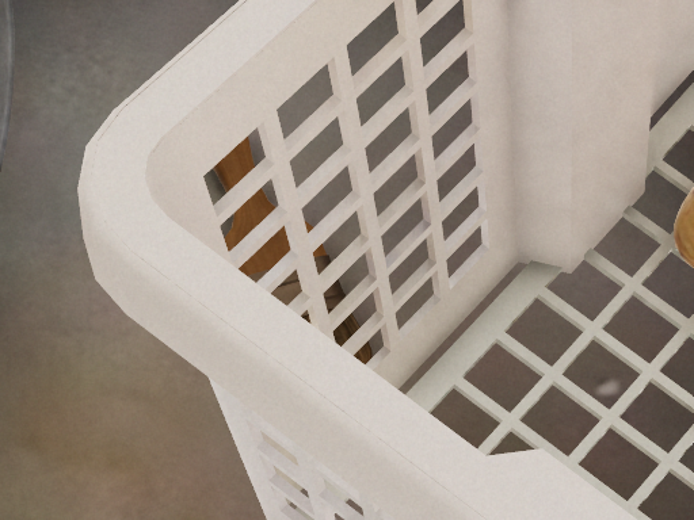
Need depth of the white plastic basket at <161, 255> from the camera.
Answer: Approx. 352 mm
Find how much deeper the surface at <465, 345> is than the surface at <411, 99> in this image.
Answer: Approx. 93 mm
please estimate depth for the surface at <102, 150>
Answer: Approx. 361 mm
